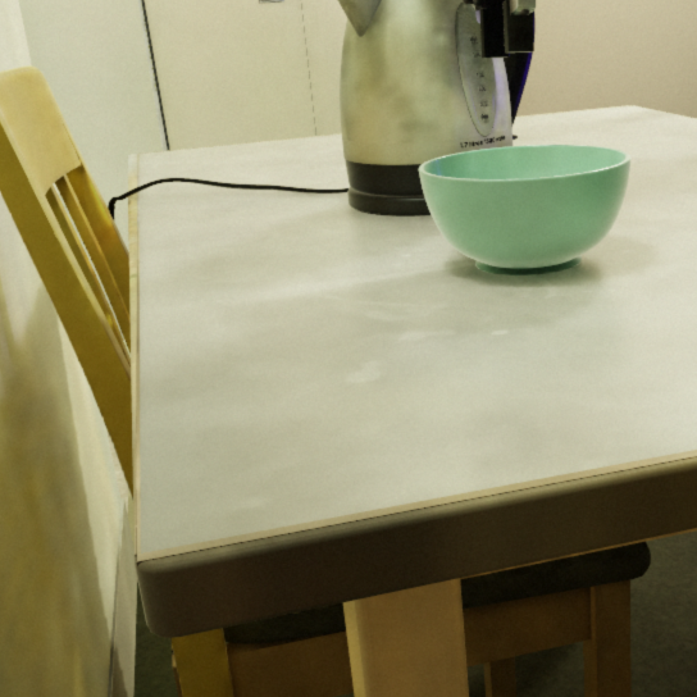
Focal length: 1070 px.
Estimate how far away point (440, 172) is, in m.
0.793
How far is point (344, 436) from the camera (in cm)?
49.9
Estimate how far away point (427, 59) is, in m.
0.915
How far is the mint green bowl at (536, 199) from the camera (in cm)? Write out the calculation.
True span ≈ 13.1 cm
Edges: (429, 210), (619, 210)
Apparent span = 619 − 429 = 190 px
Depth = focal length × true span ÷ apparent span = 1070 × 13.1 ÷ 190 = 73.8 cm
